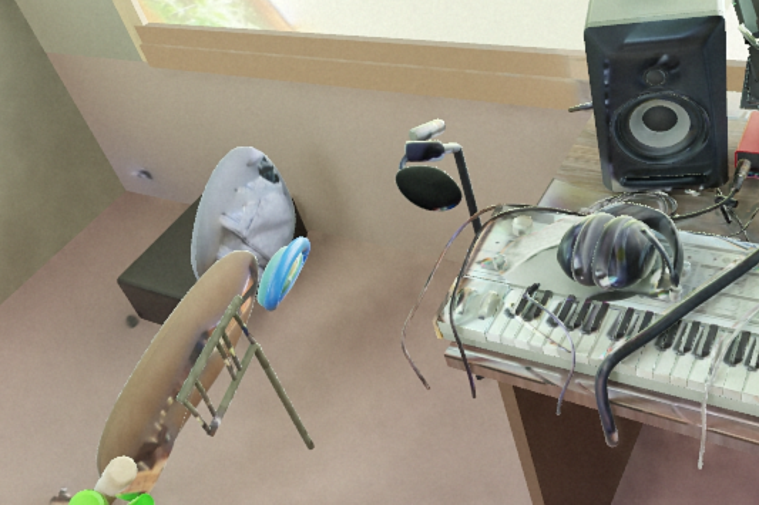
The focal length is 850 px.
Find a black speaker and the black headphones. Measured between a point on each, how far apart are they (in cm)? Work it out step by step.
Black speaker: pixel (631, 70), depth ~ 110.4 cm
Black headphones: pixel (594, 256), depth ~ 101.2 cm
Gap in the image plane ~ 24.5 cm
Depth gap = 110.4 - 101.2 = 9.2 cm
Straight-line distance = sqrt(gap in the image plane**2 + depth gap**2) = sqrt(24.5**2 + 9.2**2) = 26.2 cm
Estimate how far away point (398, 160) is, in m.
2.210
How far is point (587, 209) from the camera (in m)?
1.242
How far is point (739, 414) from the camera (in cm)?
93.6
